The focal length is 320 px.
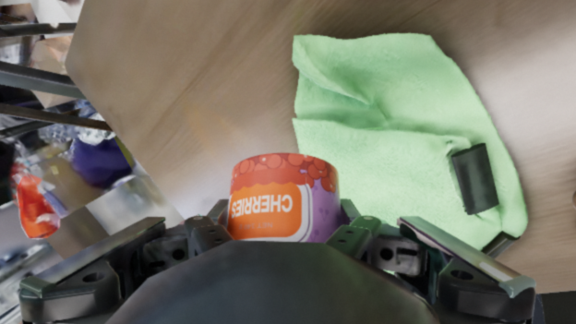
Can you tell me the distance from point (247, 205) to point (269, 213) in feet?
0.042

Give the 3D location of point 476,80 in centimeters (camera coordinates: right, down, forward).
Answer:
(11.8, -5.1, 19.5)

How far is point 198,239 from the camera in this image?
0.353ft

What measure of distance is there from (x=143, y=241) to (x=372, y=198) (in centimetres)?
18.9

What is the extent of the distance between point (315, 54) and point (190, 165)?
23.1 cm

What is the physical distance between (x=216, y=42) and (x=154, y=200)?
5.958 feet

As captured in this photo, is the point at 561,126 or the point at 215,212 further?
the point at 561,126

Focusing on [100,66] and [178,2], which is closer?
[178,2]

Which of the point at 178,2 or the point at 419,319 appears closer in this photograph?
the point at 419,319

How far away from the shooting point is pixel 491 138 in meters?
0.202

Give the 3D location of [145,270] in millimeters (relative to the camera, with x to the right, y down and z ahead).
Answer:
(-59, 45, 132)

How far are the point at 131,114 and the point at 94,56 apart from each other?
0.250 feet

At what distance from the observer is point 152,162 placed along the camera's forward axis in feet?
1.376

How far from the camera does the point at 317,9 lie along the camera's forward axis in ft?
0.729

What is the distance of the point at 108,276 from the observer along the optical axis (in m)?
0.091

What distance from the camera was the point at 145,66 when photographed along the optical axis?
338mm

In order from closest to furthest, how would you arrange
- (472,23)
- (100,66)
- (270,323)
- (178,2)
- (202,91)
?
1. (270,323)
2. (472,23)
3. (178,2)
4. (202,91)
5. (100,66)

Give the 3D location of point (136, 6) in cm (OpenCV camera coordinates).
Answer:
(-14.6, -14.9, 30.4)

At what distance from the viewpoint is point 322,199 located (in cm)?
15.5

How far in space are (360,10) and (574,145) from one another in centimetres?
15.4

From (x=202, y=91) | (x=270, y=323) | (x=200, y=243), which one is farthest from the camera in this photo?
(x=202, y=91)

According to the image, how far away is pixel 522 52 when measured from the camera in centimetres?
17.8

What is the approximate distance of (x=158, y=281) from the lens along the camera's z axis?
5.4 centimetres
